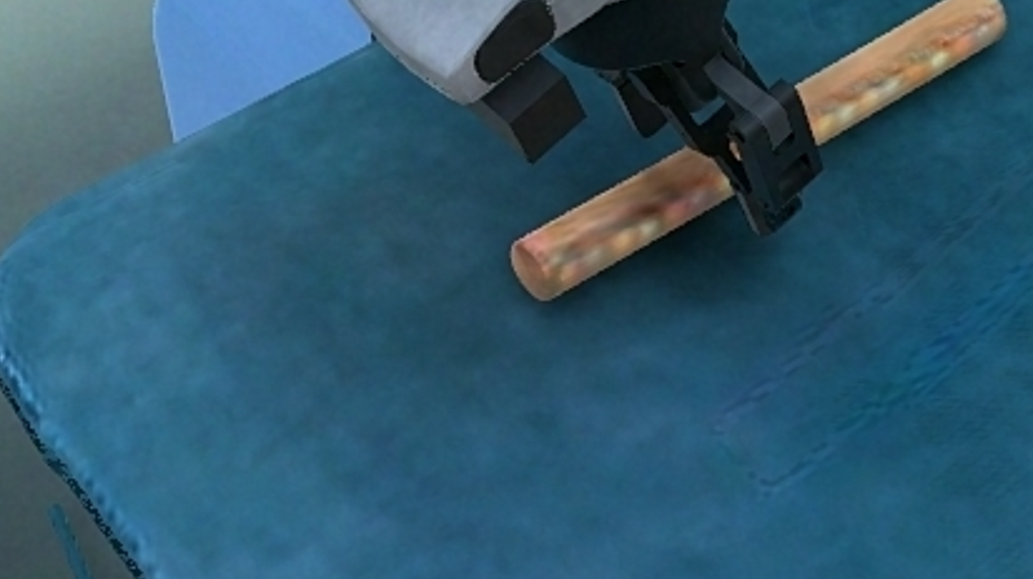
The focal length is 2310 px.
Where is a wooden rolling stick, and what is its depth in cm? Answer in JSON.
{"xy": [618, 236], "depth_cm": 89.5}
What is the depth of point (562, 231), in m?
0.890
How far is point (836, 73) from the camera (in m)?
0.940
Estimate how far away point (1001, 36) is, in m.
0.974
